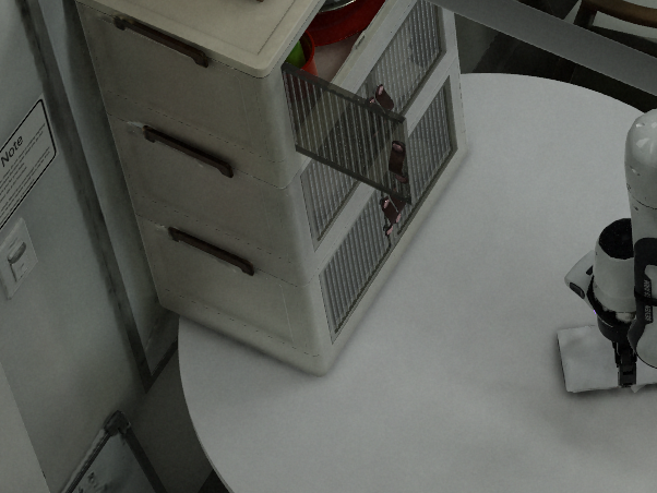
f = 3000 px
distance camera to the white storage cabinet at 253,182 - 4.1 m
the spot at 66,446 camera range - 4.6 m
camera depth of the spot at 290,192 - 4.1 m
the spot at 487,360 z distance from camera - 4.5 m
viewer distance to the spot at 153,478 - 4.9 m
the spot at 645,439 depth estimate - 4.4 m
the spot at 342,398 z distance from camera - 4.5 m
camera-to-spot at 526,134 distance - 4.7 m
